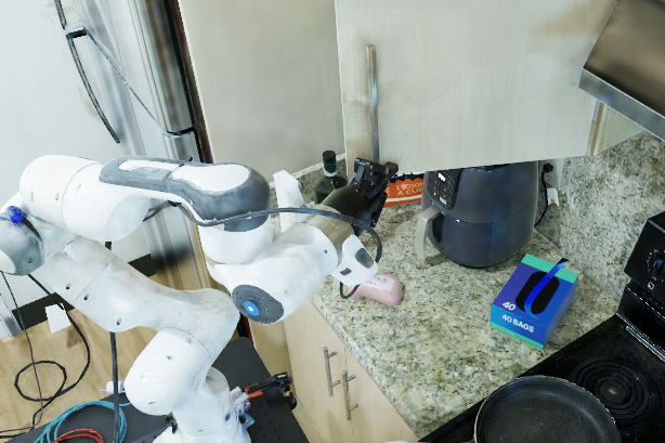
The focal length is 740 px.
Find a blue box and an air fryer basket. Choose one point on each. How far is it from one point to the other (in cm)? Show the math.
Blue box: pixel (538, 312), depth: about 165.7 cm
Air fryer basket: pixel (448, 231), depth: about 179.2 cm
Difference across the image: about 26.5 cm
Depth difference = 179.2 - 165.7 = 13.5 cm
Total distance = sqrt(difference across the image^2 + depth difference^2) = sqrt(26.5^2 + 13.5^2) = 29.7 cm
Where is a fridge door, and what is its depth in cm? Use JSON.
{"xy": [142, 42], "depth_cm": 158.8}
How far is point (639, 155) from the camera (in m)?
1.552
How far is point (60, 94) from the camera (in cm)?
245.7
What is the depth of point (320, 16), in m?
1.757
